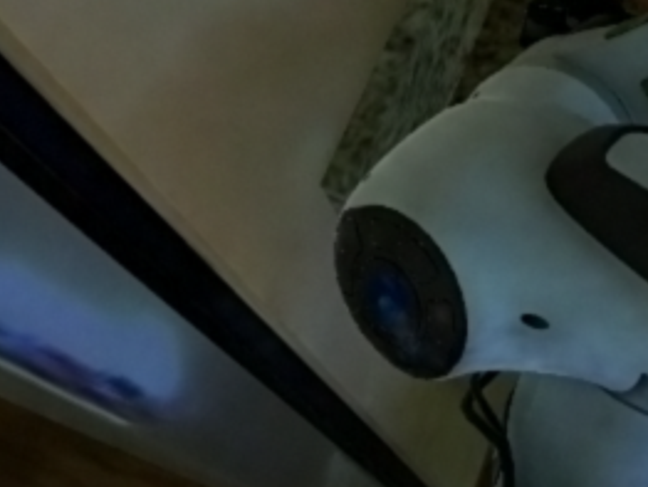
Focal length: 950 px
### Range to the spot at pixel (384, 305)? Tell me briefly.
The depth of the spot at pixel (384, 305) is 13.8 inches.

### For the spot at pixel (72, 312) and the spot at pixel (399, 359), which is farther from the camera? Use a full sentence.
Depth comparison of the spot at pixel (72, 312) and the spot at pixel (399, 359): the farther is the spot at pixel (72, 312).

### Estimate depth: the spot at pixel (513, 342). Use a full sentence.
From the viewpoint of this photo, the spot at pixel (513, 342) is 13.2 inches away.

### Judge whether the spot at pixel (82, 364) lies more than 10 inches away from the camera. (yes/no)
yes

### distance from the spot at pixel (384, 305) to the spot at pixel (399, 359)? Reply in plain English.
Straight-line distance, the spot at pixel (384, 305) to the spot at pixel (399, 359): 1.0 inches.

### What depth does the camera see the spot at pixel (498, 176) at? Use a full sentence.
The camera is separated from the spot at pixel (498, 176) by 13.6 inches.

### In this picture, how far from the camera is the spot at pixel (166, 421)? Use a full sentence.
The distance from the camera to the spot at pixel (166, 421) is 22.6 inches.

